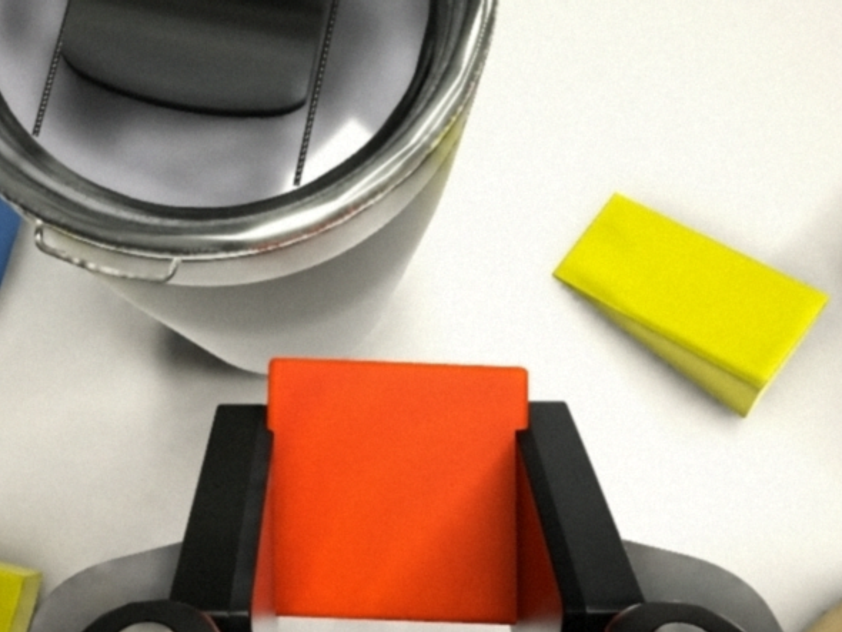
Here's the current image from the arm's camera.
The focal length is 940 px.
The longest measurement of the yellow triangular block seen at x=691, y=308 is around 62 millimeters.
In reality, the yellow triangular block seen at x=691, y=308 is 32 millimeters wide.
